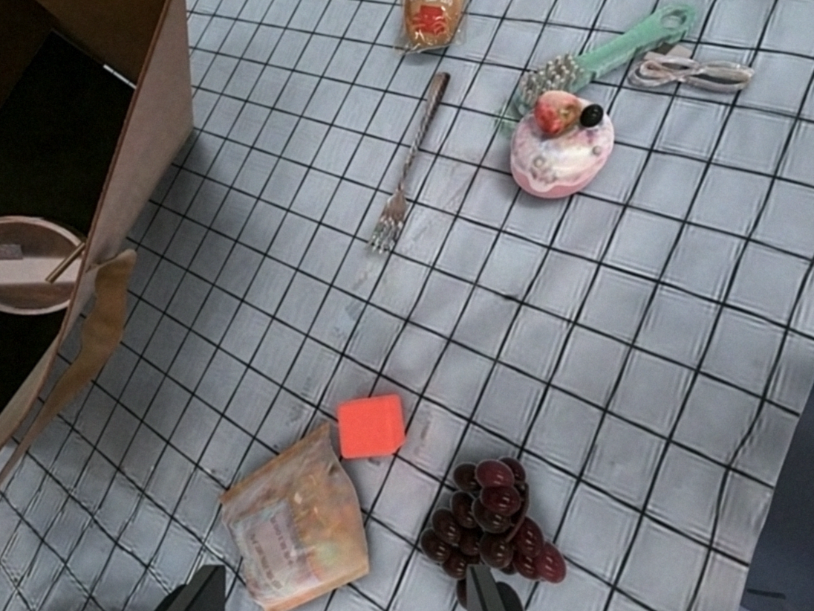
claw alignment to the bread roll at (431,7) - 1.9 in to the right; 13.9 in up
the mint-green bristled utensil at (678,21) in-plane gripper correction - 9.3 in to the right; 12.8 in up
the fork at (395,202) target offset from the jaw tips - 0.7 in to the right; 7.7 in up; 6.1 in forward
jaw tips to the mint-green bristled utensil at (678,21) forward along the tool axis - 4.6 in
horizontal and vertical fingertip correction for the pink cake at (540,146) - 4.7 in to the right; 8.5 in up
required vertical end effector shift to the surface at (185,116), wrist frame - 10.8 in up
